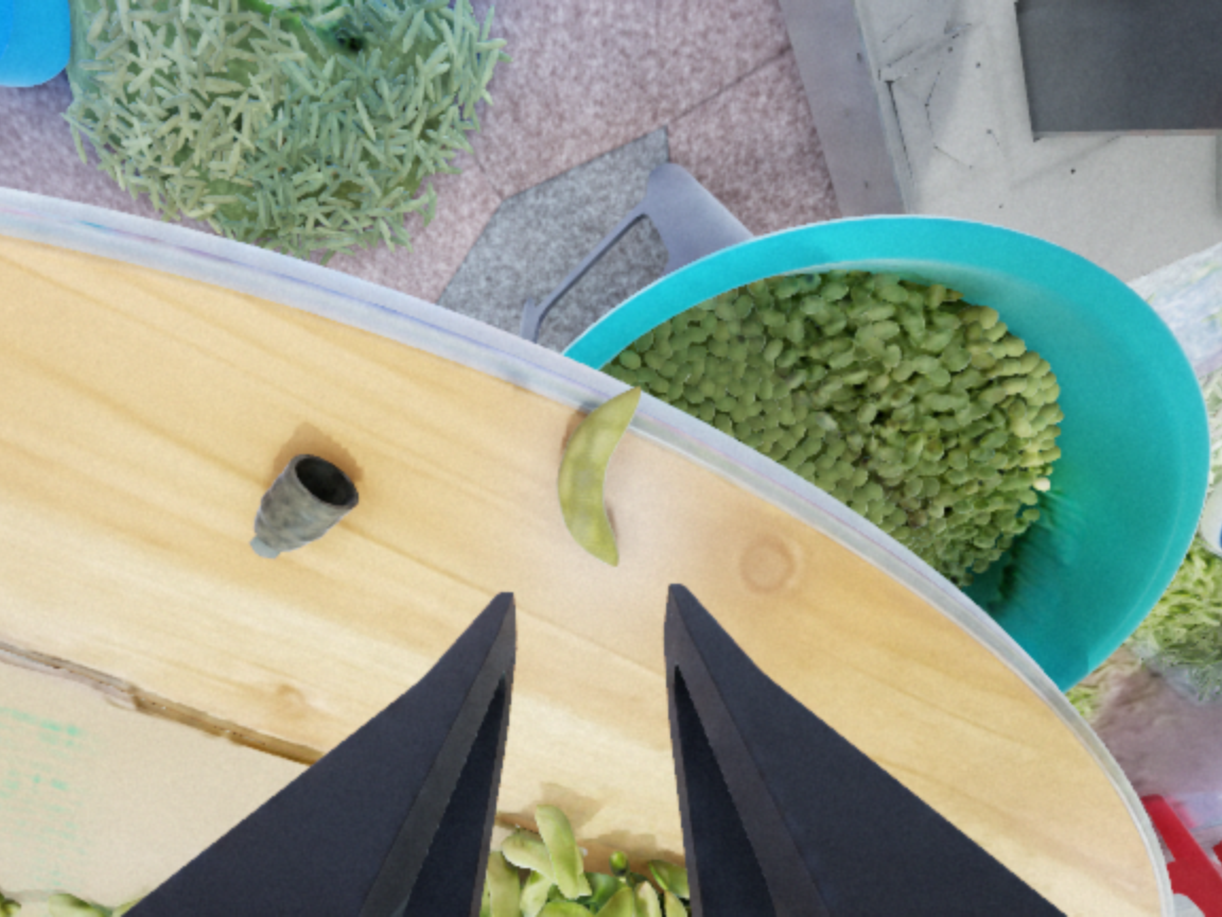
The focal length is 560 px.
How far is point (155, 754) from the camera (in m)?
0.215
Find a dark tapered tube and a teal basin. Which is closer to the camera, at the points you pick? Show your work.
Dark tapered tube: pixel (276, 525), depth: about 14.6 cm
Teal basin: pixel (1070, 599), depth: about 33.3 cm
Comparison: 14.6 < 33.3
Answer: dark tapered tube
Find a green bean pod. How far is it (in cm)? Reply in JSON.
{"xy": [599, 442], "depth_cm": 13.7}
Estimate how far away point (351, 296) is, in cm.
13.3
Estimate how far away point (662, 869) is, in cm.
24.4
